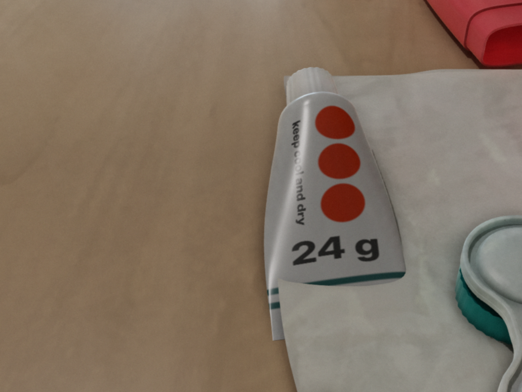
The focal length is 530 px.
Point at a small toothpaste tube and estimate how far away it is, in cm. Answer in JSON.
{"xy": [314, 178], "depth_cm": 14.7}
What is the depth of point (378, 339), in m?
0.123
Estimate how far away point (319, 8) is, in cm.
25.9
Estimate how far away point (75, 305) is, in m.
0.137
